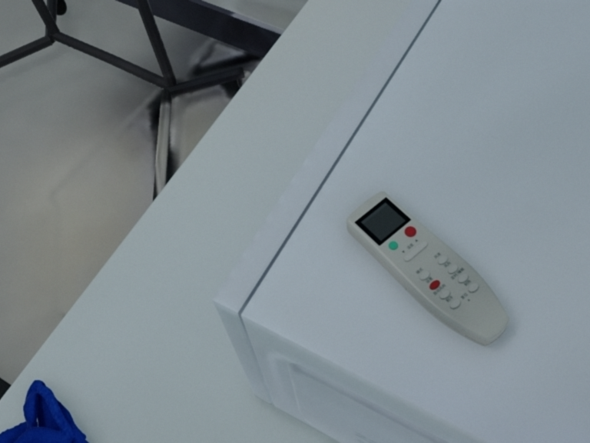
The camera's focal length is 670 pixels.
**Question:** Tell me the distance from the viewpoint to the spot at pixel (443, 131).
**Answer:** 0.532 meters.

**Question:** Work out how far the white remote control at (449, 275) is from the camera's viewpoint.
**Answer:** 0.452 meters.

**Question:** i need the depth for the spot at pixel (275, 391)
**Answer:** 0.614 meters.

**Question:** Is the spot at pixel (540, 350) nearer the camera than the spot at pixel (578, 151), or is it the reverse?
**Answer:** The spot at pixel (540, 350).

